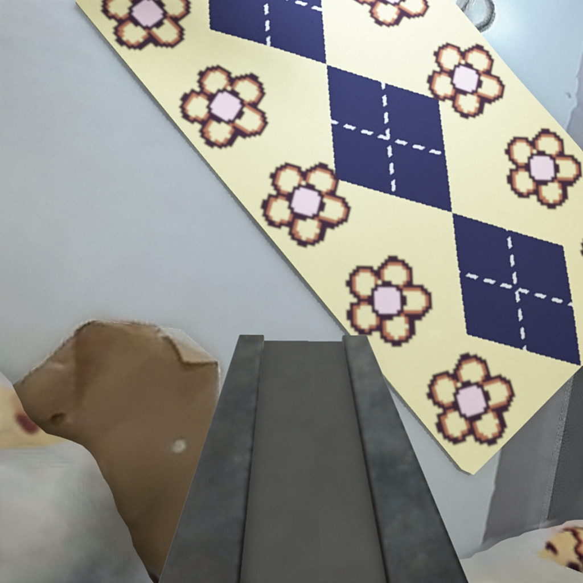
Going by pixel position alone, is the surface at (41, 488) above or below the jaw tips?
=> Below
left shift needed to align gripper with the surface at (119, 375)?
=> Yes
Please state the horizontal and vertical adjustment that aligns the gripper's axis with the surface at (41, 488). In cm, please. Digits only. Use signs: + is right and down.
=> (-7.4, 5.8)
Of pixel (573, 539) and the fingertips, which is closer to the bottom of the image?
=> Pixel (573, 539)
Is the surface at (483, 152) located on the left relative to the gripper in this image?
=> No
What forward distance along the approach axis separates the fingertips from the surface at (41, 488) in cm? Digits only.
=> 2.9
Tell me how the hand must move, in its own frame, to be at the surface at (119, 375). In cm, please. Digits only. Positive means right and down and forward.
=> (-6.3, 4.7, 6.8)
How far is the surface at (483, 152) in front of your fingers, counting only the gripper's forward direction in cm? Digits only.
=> 13.4
